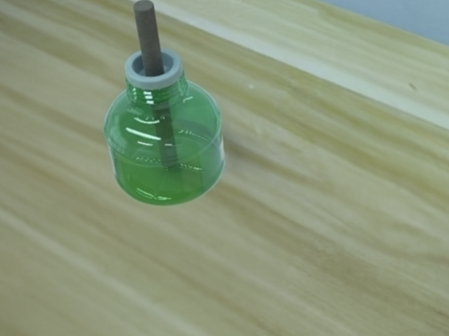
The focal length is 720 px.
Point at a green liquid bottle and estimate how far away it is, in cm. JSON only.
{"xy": [157, 168], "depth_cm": 27.6}
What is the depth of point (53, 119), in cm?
33.1
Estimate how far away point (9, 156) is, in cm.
31.3
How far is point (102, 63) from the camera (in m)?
0.361
